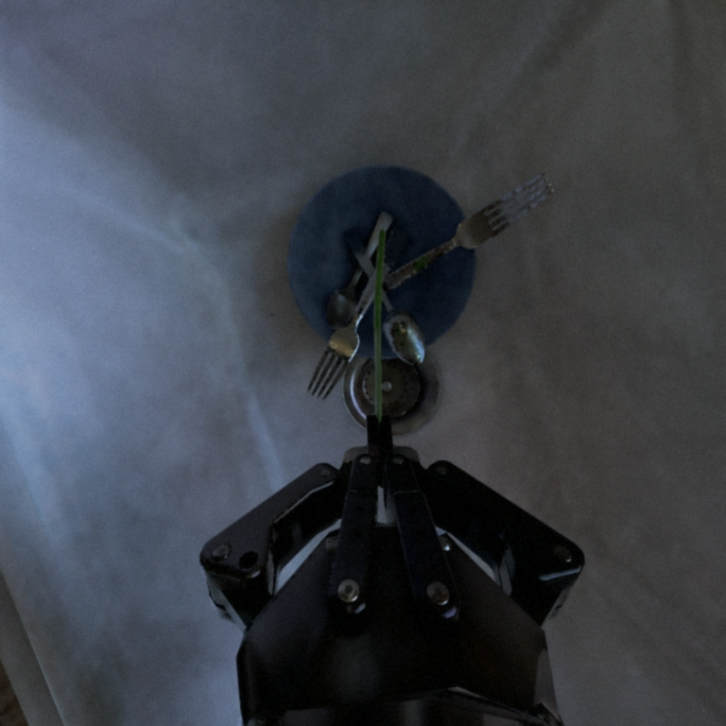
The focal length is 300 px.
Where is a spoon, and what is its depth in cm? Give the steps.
Position in the image: (402, 333)
Edges: (383, 334), (415, 318)
Apparent size = sqrt((415 - 383)^2 + (334 - 318)^2) = 36 px
True size: about 3.3 cm
Distance from the camera = focal length * true size / apparent size = 300 * 3.3 / 36 = 27.5 cm
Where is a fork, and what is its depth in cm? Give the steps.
Position in the image: (476, 236)
Edges: (459, 224), (473, 247)
Apparent size = sqrt((473 - 459)^2 + (247 - 224)^2) = 27 px
True size: about 2.4 cm
Distance from the camera = focal length * true size / apparent size = 300 * 2.4 / 27 = 26.7 cm
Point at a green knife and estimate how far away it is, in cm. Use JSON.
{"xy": [383, 238], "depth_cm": 23.3}
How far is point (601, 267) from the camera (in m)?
0.227
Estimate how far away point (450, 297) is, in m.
0.301
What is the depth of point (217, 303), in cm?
33.1
